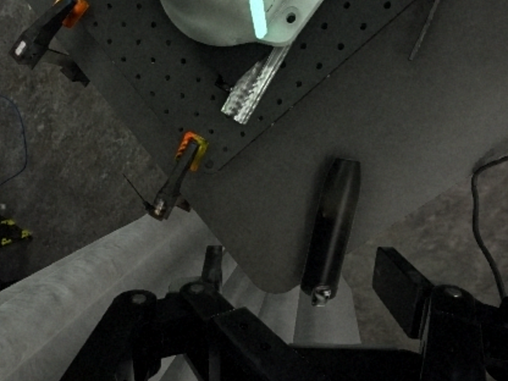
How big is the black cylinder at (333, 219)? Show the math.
Physical size ≈ 15.3 cm
Edges: (313, 306), (348, 159)
Size in pixels = √((348 − 313)² + (306 − 159)²) = 151 px
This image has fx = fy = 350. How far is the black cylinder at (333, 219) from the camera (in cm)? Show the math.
Distance = focal length × physical size ÷ size in pixels = 350 × 15.3 ÷ 151 = 35.5 cm
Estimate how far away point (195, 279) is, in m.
0.133
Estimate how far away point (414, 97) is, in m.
0.342
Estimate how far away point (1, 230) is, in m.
1.610
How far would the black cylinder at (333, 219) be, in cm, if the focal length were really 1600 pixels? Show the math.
Distance = focal length × physical size ÷ size in pixels = 1600 × 15.3 ÷ 151 = 162.1 cm
